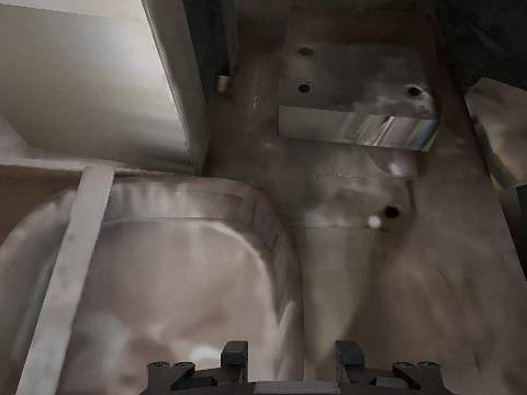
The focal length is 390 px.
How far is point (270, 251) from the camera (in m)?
0.22
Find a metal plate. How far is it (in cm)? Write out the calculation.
Position in the image: (339, 75)
Endpoints: (281, 67), (439, 83)
Apparent size = sqrt((439 - 281)^2 + (83 - 67)^2) = 159 px
Real size ≈ 11.3 cm
Depth = focal length * real size / apparent size = 390 * 11.3 / 159 = 27.7 cm
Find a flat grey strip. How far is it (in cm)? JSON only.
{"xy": [64, 300], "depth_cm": 17.7}
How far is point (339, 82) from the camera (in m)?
0.28
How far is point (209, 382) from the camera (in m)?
0.12
